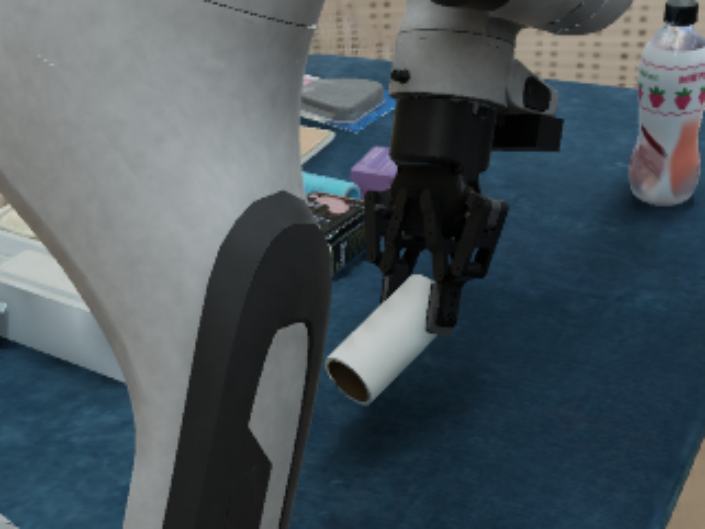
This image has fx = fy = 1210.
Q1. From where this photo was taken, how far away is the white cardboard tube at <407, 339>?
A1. 90.3 cm

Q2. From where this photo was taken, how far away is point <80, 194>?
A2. 34.2 cm

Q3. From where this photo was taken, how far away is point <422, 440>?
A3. 98.0 cm

